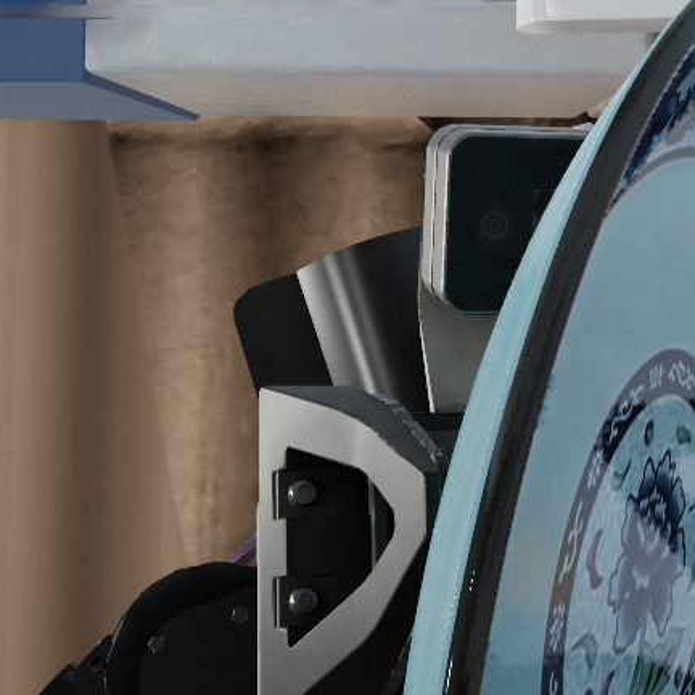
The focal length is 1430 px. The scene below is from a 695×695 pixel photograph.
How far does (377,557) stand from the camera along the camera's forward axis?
0.941 feet

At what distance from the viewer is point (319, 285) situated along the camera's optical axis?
40.7 centimetres

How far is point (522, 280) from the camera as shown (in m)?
0.138

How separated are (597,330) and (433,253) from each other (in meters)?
0.150

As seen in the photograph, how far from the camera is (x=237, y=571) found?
385mm

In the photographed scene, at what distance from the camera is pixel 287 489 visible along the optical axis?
0.293 meters

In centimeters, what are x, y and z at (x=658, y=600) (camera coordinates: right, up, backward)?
(4.6, -3.7, -21.2)

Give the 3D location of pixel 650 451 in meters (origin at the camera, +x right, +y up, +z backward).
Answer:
(0.043, -0.015, -0.201)

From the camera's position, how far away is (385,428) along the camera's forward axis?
0.260m

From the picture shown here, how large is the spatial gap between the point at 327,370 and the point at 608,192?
0.277m

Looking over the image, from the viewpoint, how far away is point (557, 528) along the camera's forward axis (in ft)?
0.576

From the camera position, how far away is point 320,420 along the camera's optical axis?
280 millimetres

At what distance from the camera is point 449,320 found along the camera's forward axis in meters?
0.345

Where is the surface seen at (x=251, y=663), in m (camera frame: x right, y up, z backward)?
(-0.024, -0.079, -0.375)

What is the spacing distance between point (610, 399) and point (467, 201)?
0.440 feet
